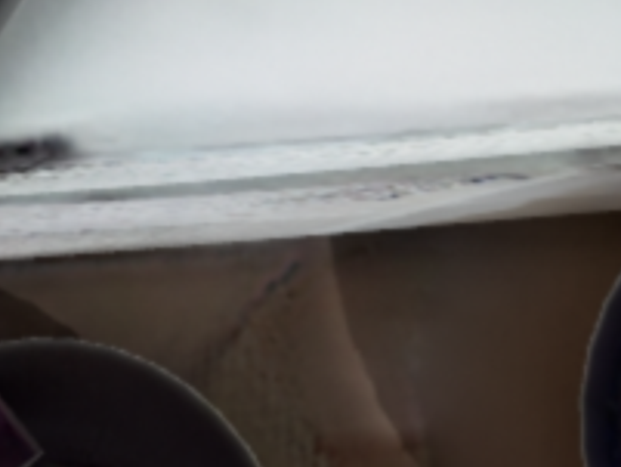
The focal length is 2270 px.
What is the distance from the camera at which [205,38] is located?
294 millimetres

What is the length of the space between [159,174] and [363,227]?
1.87 inches

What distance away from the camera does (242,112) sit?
0.292 meters

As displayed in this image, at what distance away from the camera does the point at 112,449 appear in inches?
11.91

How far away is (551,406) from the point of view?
0.335 m

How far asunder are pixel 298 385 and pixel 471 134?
58mm

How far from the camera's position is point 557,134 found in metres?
0.299

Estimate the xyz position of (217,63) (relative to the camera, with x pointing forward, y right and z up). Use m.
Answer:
(0.293, -0.012, 0.022)

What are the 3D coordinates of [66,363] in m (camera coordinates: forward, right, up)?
(0.305, -0.033, -0.017)

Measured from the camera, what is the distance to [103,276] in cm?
33.8

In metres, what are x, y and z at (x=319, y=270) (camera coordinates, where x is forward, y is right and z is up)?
(0.338, 0.001, -0.006)

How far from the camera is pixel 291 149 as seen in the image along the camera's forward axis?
0.961ft

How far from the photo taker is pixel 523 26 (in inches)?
11.66

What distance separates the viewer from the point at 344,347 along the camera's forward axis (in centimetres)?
33.6
